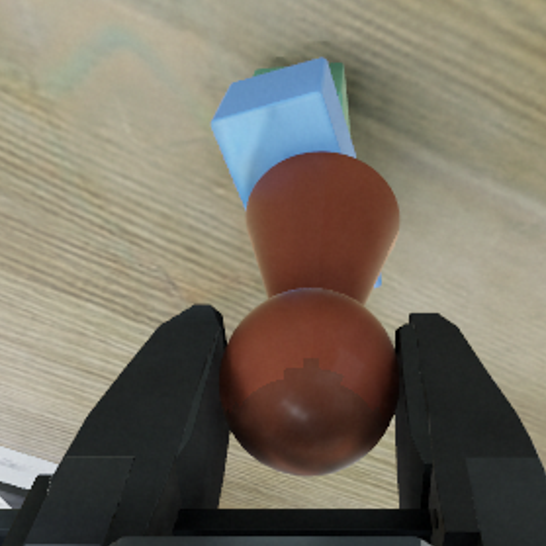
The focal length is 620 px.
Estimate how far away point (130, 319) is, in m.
0.26
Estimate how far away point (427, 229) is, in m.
0.23
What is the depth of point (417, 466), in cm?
8.6
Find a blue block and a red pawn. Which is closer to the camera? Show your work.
Blue block: at (263, 134), depth ≈ 15.2 cm
Red pawn: at (294, 386), depth ≈ 9.6 cm
Compare the depths: 9.6 < 15.2
Answer: red pawn
